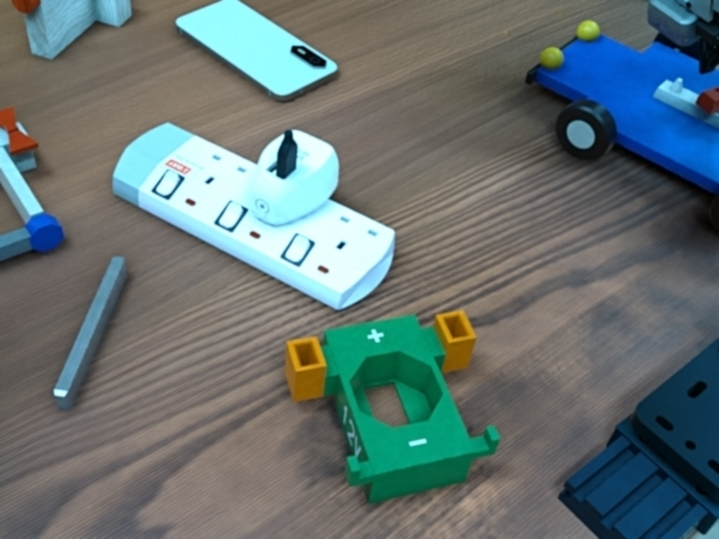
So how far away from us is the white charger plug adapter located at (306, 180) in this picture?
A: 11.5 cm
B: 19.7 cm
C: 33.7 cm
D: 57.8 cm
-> D
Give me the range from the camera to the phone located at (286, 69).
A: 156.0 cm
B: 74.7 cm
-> B
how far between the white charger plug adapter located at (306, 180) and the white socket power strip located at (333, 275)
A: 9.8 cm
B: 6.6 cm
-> B
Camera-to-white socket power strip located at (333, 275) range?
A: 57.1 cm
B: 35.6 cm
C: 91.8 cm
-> A
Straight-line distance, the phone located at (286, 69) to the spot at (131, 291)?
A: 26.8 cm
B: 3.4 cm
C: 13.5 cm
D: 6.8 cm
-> A
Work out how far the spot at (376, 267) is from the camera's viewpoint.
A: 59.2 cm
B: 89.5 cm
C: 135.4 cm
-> A
